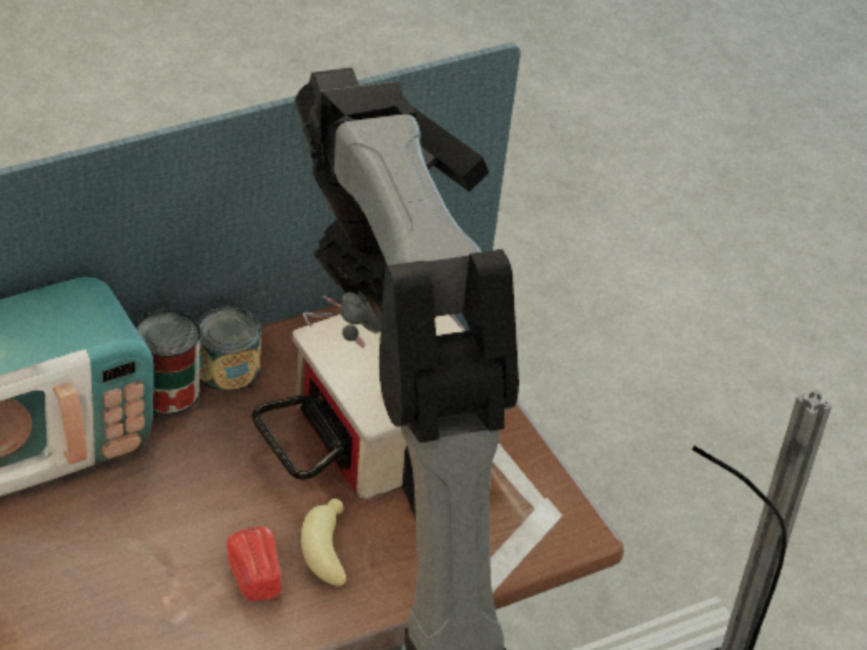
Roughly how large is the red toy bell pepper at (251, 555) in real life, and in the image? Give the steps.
True size: about 6.4 cm
Opposite edges: (247, 529), (260, 599)
Apparent size = sqrt((260 - 247)^2 + (599 - 529)^2) = 71 px
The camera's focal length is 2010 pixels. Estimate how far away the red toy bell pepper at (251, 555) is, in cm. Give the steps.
Depth = focal length * true size / apparent size = 2010 * 6.4 / 71 = 181.2 cm
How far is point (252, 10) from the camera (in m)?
3.599
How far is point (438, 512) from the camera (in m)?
1.502
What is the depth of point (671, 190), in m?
3.292
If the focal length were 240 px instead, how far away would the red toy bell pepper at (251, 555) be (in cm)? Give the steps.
Depth = focal length * true size / apparent size = 240 * 6.4 / 71 = 21.6 cm
